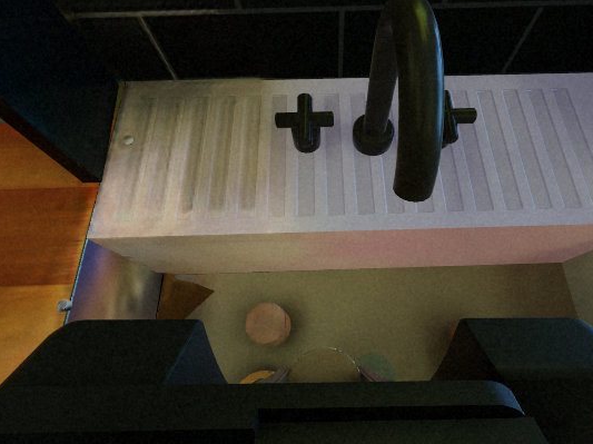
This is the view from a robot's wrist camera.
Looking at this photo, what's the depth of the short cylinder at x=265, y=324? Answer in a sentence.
The short cylinder at x=265, y=324 appears at a camera distance of 23.4 centimeters.
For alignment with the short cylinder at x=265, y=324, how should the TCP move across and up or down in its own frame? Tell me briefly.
The gripper should go 4.0 centimeters left and 4.0 centimeters down.
